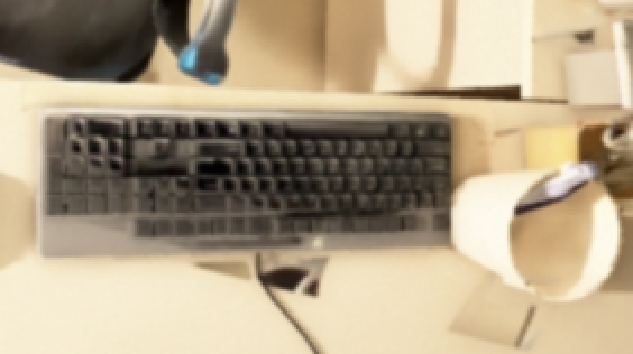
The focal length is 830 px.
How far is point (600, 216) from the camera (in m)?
0.84
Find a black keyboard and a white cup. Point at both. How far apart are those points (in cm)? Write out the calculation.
Black keyboard: at (362, 180), depth ≈ 87.7 cm
White cup: at (544, 263), depth ≈ 88.3 cm
Gap in the image plane ≈ 21.4 cm
Depth gap = 88.3 − 87.7 = 0.6 cm
Distance = √(gap in the image plane² + depth gap²) = √(21.4² + 0.6²) = 21.4 cm
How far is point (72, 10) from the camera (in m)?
1.07
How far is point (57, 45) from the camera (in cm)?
108.7
